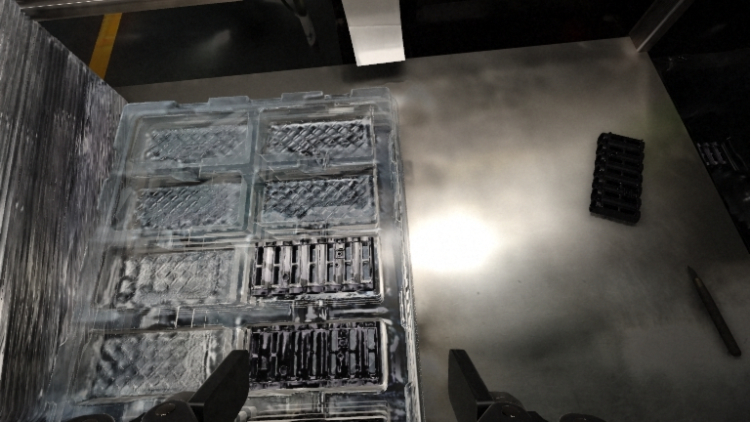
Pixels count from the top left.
<question>What's the distance to point [425, 339] from the camera position?</question>
<answer>479 millimetres</answer>
<question>Check whether point [473, 321] sits less than 180 millimetres away from the jaw tips.</question>
<answer>no</answer>
<question>Would you say point [443, 384] is less than 880 millimetres from the gripper's fingertips?</question>
<answer>yes</answer>
<question>Is the gripper currently to the right of point [425, 339], so that it must move left?</question>
<answer>no</answer>
